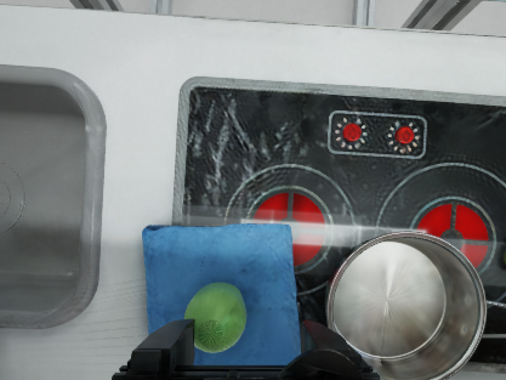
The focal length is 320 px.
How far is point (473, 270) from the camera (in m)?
0.20
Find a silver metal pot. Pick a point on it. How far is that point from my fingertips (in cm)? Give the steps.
Where the fingertips would meet: at (246, 342), depth ~ 16.7 cm
Silver metal pot: at (415, 296), depth ~ 22.4 cm
Ahead = object depth - fingertip depth = 22.4 - 16.7 = 5.7 cm
Right of the fingertips ~ 11.6 cm
Down from the fingertips ~ -1.1 cm
Distance = sqrt(ahead**2 + right**2 + down**2) = sqrt(5.7**2 + 11.6**2 + (-1.1)**2) = 13.0 cm
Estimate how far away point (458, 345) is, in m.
0.20
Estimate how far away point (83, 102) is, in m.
0.22
